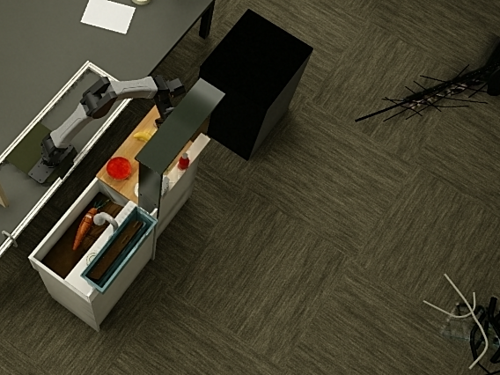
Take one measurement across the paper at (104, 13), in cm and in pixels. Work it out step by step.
Actual size: about 20.2 cm
Opposite edges: (85, 8), (130, 21)
Size in the image = sqrt((130 - 85)^2 + (21 - 8)^2) = 47 px
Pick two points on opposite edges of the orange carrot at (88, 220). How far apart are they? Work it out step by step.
Actual size: about 20.7 cm
Opposite edges: (74, 240), (103, 199)
Size in the image = sqrt((103 - 74)^2 + (240 - 199)^2) = 50 px
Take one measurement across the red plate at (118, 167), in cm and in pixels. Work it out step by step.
Actual size: about 9.8 cm
Opposite edges: (106, 168), (132, 168)
Size in the image = 132 - 106 = 26 px
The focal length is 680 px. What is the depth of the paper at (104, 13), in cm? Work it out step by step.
Distance from the camera = focal length * actual size / size in the image = 680 * 20.2 / 47 = 292.3 cm
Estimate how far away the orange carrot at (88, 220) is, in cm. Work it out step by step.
Distance from the camera = focal length * actual size / size in the image = 680 * 20.7 / 50 = 281.5 cm
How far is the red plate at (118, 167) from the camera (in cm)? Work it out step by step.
Distance from the camera = focal length * actual size / size in the image = 680 * 9.8 / 26 = 256.3 cm
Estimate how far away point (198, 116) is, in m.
2.238
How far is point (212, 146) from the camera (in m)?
3.303
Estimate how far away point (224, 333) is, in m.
2.967
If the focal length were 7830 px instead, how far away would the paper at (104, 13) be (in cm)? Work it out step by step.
Distance from the camera = focal length * actual size / size in the image = 7830 * 20.2 / 47 = 3365.2 cm
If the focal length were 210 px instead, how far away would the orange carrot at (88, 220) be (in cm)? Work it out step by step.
Distance from the camera = focal length * actual size / size in the image = 210 * 20.7 / 50 = 86.9 cm
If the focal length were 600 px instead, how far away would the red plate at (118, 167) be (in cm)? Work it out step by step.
Distance from the camera = focal length * actual size / size in the image = 600 * 9.8 / 26 = 226.2 cm
